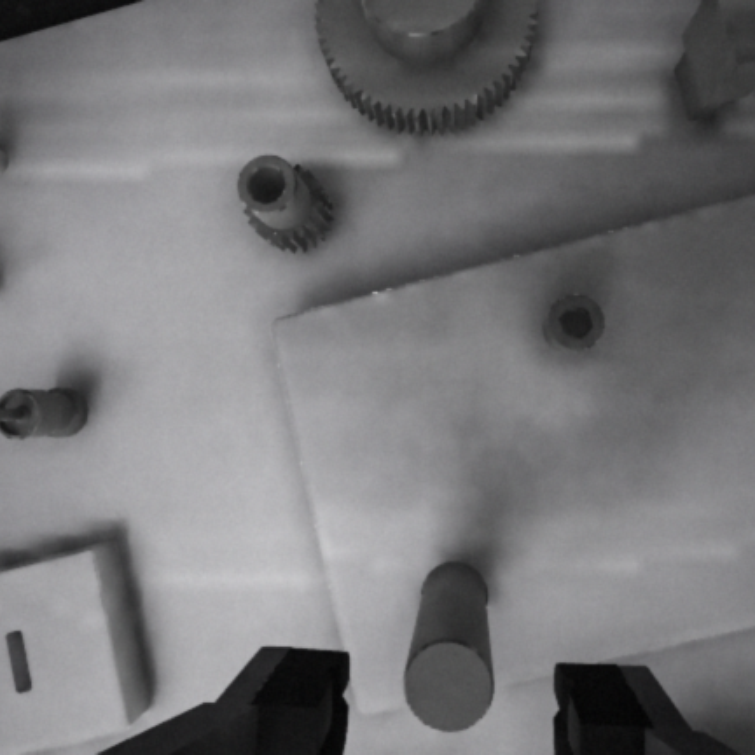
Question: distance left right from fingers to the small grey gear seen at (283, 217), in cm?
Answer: Left 4.5cm

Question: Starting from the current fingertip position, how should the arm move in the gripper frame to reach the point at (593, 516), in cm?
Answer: Right 3.5cm, up 2.2cm, forward 3.6cm

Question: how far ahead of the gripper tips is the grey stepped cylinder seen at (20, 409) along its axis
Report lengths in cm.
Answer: About 3.4cm

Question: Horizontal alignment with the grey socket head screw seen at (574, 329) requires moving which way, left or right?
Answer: Right

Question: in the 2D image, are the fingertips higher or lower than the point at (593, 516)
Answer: Lower

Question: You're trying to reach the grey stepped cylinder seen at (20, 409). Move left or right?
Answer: Left

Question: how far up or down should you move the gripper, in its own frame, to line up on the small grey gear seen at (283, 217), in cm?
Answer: Up 9.9cm

